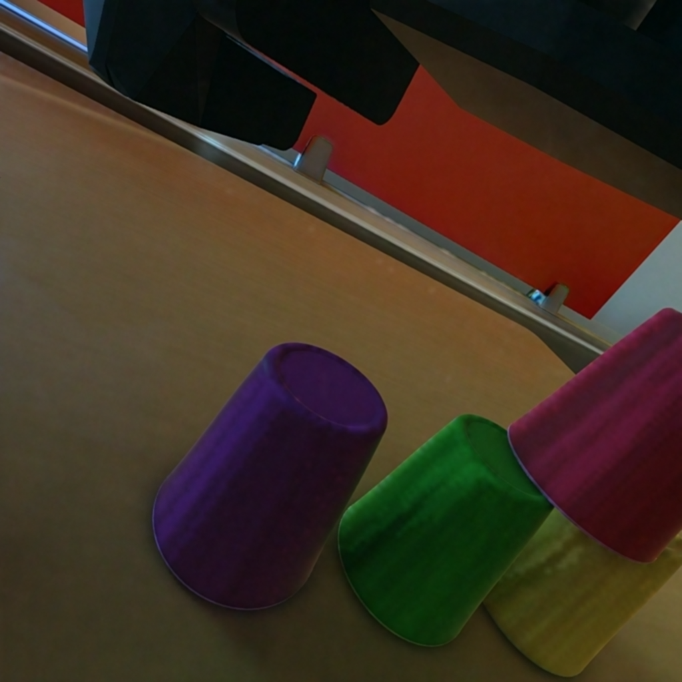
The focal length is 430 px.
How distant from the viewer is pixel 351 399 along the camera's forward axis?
16.1 cm

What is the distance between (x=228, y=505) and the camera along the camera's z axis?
15.0cm

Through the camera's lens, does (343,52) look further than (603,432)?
No

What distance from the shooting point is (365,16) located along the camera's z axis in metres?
0.096

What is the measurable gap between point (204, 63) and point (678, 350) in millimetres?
176

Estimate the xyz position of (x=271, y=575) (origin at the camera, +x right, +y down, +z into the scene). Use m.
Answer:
(-0.026, 0.087, 0.160)

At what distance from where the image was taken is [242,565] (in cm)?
15.5

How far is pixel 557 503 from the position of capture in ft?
0.562

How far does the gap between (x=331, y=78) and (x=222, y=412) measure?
0.377ft

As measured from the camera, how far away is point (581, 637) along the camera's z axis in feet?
0.679

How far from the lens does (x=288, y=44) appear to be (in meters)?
0.085

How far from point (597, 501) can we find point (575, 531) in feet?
0.182

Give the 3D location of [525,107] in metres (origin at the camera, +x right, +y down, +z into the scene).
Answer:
(0.031, -0.039, 0.072)

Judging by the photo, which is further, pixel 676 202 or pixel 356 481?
pixel 356 481

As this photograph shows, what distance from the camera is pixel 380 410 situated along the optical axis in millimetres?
164

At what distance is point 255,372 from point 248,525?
0.172 feet

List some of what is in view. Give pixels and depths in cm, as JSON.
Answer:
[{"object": "purple plastic cup", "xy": [286, 420], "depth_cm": 13.9}, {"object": "green plastic cup", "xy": [439, 551], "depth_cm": 17.6}]

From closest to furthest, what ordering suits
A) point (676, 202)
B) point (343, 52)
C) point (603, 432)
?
point (676, 202)
point (343, 52)
point (603, 432)
